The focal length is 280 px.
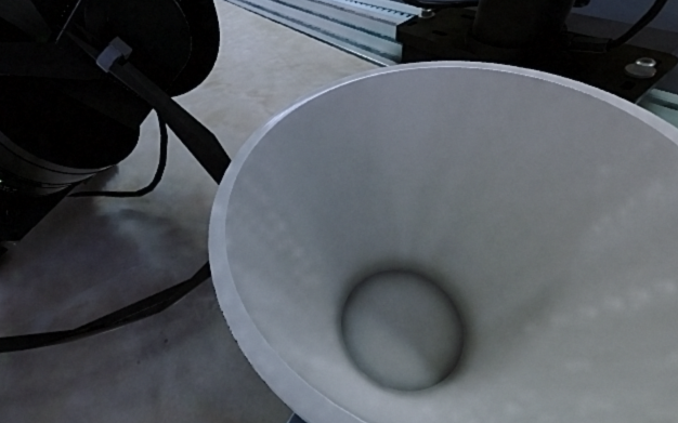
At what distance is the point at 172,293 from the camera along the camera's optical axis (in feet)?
0.40

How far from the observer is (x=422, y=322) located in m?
0.13

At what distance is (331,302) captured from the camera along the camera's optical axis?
12.6cm

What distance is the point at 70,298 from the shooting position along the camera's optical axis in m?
0.16

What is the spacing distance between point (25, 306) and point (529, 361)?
260 millimetres

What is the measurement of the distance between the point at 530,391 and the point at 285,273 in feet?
0.21

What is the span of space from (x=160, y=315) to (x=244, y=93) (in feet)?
0.76

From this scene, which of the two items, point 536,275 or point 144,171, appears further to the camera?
point 144,171

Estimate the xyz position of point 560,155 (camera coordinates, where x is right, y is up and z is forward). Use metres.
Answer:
(0.057, 0.014, 0.077)

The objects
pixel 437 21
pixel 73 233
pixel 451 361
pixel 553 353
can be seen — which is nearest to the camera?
pixel 553 353

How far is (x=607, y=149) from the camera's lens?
0.221 ft

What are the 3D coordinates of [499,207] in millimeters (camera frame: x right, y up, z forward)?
(54, 1, 98)

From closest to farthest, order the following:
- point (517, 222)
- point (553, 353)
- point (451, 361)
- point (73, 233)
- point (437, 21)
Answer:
point (553, 353) < point (517, 222) < point (451, 361) < point (73, 233) < point (437, 21)

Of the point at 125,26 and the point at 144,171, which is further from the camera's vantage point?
the point at 144,171

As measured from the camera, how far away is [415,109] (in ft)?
0.30

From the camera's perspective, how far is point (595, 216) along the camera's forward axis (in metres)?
0.07

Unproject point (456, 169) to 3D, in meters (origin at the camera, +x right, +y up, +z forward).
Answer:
(0.040, 0.014, 0.101)

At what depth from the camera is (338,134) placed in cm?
9.0

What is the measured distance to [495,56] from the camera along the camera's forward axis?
0.753ft

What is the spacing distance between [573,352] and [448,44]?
0.26m

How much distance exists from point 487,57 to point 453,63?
0.19 m

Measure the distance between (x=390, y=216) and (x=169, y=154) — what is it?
8.53 inches
